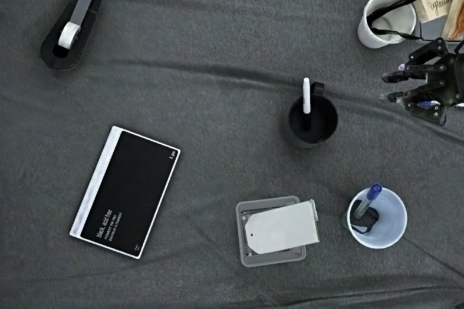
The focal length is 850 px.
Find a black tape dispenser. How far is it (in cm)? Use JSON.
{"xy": [83, 7], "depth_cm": 139.2}
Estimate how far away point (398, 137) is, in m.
1.499
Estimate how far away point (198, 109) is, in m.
1.450
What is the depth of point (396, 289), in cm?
144.2
